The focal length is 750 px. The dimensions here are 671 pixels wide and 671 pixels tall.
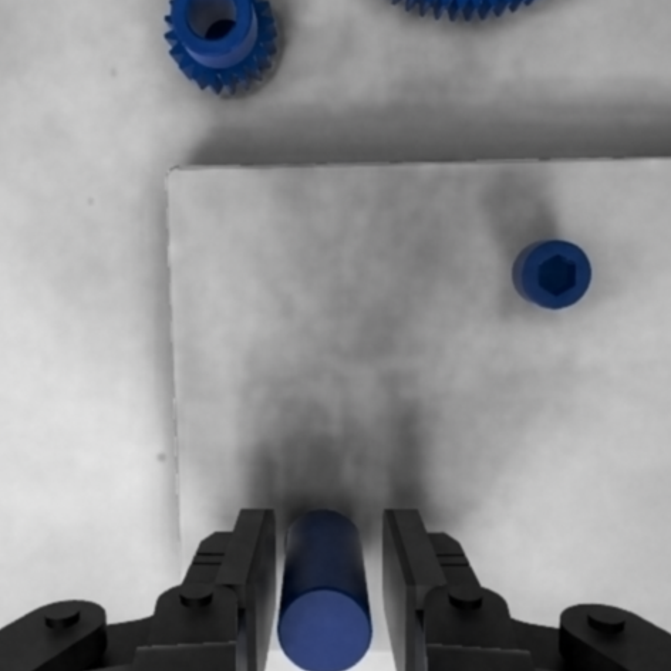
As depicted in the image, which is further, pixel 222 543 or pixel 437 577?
pixel 222 543

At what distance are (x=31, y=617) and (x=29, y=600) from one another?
82 mm

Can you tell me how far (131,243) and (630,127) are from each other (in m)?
0.111

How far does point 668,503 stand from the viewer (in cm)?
16.2

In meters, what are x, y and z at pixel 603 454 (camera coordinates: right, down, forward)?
(0.056, 0.025, 0.161)

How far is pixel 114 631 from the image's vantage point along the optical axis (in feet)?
0.366

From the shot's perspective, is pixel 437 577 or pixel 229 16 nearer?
pixel 437 577

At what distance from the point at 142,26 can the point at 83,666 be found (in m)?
0.127

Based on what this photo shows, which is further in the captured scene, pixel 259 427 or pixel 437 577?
pixel 259 427

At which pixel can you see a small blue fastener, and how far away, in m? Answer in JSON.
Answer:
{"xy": [563, 273], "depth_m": 0.146}

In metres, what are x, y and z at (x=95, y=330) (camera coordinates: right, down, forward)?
(-0.055, -0.001, 0.170)

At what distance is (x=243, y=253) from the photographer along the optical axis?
15.4 cm

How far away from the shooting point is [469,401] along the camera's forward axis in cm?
15.9

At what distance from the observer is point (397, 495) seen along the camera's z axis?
0.161m

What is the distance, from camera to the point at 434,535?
149 millimetres

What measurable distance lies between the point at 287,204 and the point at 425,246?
29 millimetres

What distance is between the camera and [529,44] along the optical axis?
0.163m

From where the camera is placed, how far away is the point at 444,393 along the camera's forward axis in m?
0.159

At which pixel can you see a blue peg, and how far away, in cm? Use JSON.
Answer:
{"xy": [312, 589], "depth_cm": 12.7}
